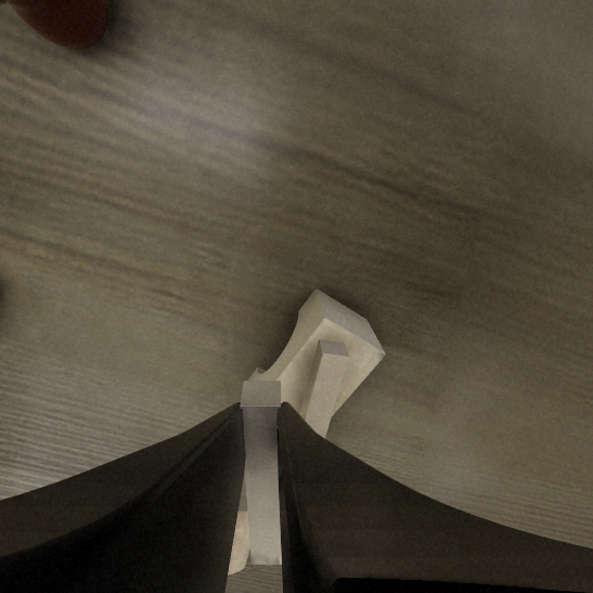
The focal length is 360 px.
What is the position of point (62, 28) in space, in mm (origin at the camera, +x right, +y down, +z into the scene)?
(-68, -77, 100)

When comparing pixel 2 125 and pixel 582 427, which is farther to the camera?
pixel 582 427

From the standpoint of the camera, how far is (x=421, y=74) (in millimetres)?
126

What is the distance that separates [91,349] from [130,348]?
0.017 m

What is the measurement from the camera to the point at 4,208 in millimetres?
133

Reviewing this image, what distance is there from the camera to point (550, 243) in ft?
0.506

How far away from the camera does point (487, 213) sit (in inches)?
5.79

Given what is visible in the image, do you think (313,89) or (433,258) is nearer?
(313,89)

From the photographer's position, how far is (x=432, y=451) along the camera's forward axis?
0.198m

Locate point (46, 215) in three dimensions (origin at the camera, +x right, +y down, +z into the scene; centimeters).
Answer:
(-9.7, -3.2, 13.5)

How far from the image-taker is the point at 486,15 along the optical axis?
120mm

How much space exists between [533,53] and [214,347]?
0.166 m

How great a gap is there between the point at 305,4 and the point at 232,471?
0.139 metres

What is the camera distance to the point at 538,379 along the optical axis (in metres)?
0.183

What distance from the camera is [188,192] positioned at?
5.35 inches

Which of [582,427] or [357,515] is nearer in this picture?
[357,515]

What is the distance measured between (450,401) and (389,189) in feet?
0.370
